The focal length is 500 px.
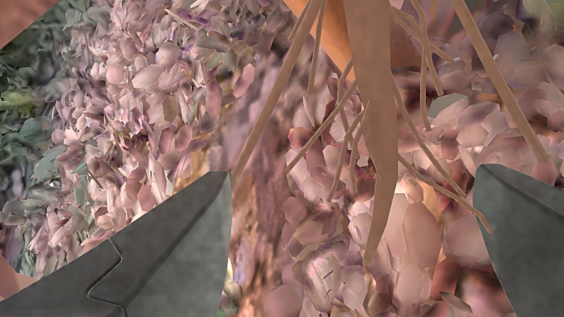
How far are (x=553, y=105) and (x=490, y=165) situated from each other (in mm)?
69

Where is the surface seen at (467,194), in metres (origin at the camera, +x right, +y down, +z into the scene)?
(0.063, 0.012, 0.167)

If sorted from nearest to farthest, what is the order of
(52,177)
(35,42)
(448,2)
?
(448,2)
(52,177)
(35,42)

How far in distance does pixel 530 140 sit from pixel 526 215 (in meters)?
0.017

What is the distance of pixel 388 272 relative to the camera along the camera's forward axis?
6.93 inches

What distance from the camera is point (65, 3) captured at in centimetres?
58.8

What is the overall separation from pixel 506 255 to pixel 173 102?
205mm

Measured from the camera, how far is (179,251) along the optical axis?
0.072 m

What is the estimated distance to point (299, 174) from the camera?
22.4 centimetres

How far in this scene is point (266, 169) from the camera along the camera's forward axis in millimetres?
254

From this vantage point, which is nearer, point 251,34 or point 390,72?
point 390,72

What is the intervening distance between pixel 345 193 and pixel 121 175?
0.581ft

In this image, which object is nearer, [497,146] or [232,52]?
[497,146]

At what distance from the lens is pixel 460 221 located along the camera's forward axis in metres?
0.159

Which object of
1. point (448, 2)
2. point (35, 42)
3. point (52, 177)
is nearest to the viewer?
point (448, 2)

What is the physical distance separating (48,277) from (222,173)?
43 mm

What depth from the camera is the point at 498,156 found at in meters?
0.156

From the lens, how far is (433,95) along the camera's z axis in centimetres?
19.0

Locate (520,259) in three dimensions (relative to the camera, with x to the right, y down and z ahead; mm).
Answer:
(41, 18, 86)

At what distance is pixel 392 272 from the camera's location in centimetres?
16.4

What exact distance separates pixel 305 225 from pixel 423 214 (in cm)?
6.5

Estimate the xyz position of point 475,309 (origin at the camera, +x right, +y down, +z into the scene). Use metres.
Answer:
(0.061, 0.048, 0.157)

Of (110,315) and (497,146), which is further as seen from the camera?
(497,146)
